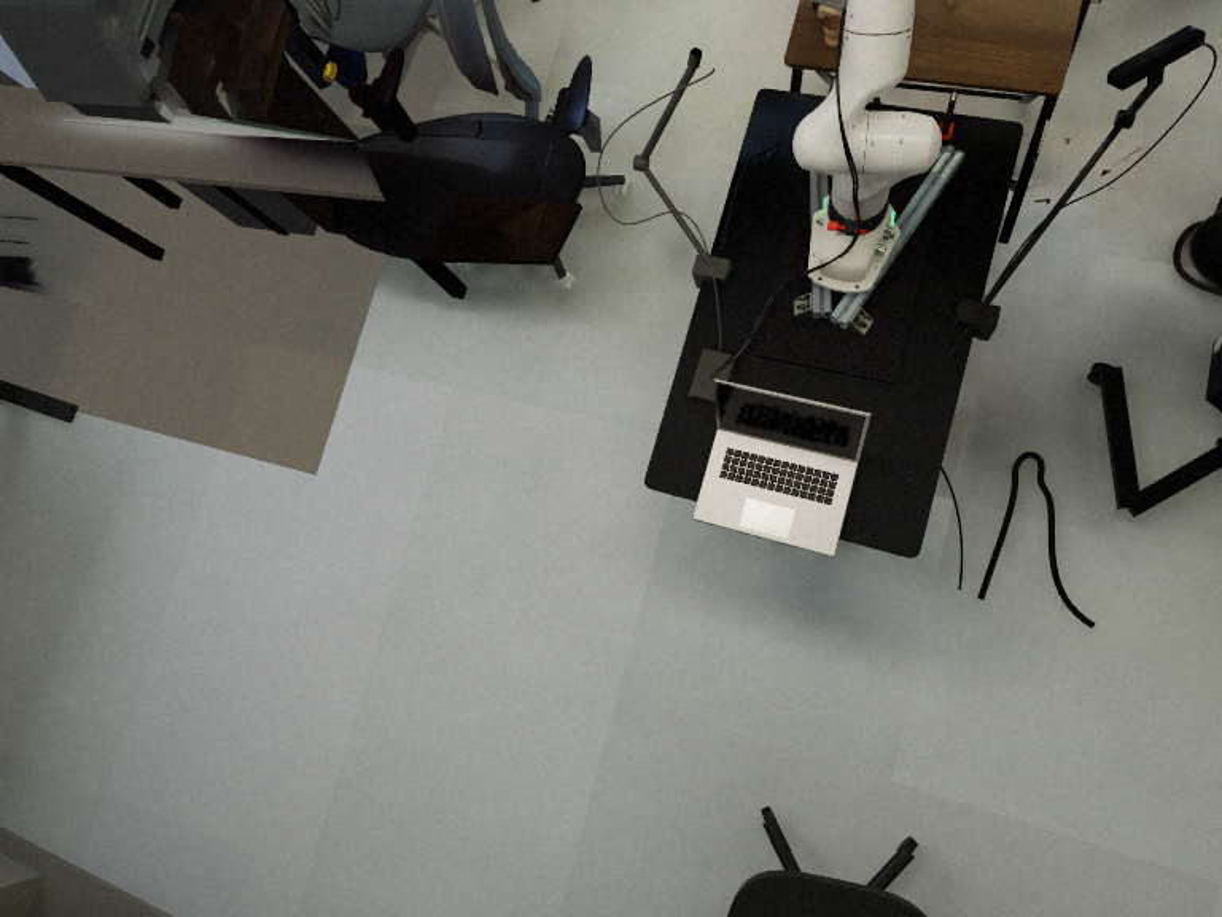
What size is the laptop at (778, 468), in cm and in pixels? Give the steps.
Real span ≈ 30.9 cm
Endpoints: (710, 453), (852, 485)
Span in the image = sqrt((852 - 710)^2 + (485 - 453)^2) = 146 px
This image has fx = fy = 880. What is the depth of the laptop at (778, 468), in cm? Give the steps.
Depth = focal length * real span / span in the image = 880 * 30.9 / 146 = 186.2 cm
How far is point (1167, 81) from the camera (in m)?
2.600
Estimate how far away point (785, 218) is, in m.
2.017
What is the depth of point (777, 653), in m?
2.538
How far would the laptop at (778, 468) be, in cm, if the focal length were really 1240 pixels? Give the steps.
Depth = focal length * real span / span in the image = 1240 * 30.9 / 146 = 262.4 cm
